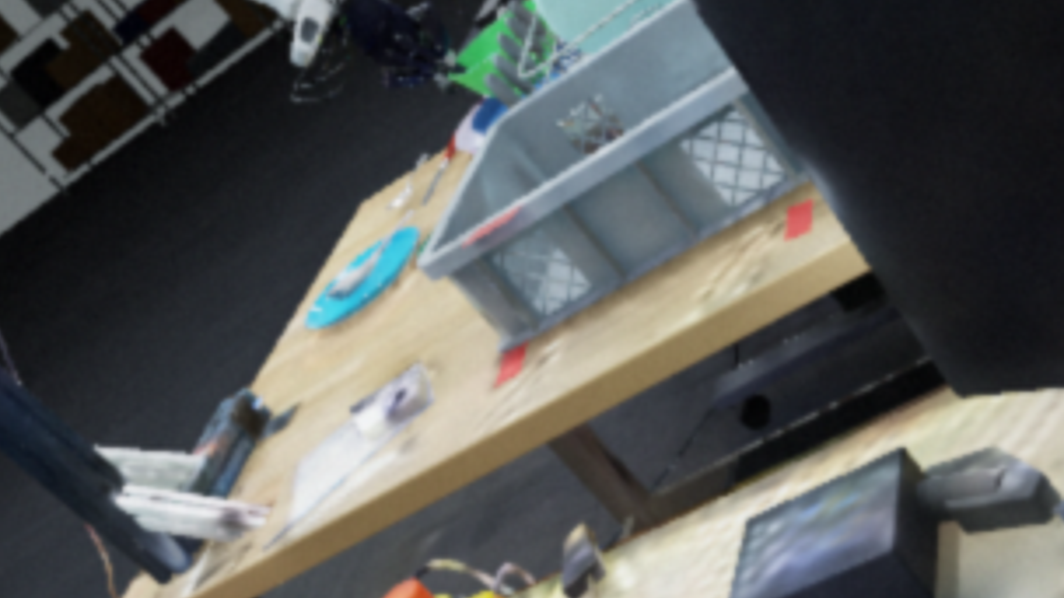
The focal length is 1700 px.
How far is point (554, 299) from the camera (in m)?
1.527
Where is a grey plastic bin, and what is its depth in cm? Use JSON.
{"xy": [670, 208], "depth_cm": 143.7}
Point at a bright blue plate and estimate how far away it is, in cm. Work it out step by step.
Location: (320, 316)
Opposite edges: (317, 328), (416, 229)
Size in pixels = sqrt((416 - 317)**2 + (328 - 229)**2) = 140 px
Real size ~ 17.0 cm
Distance = focal length * real size / size in pixels = 1700 * 17.0 / 140 = 206.4 cm
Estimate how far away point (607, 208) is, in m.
1.463
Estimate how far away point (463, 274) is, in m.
1.521
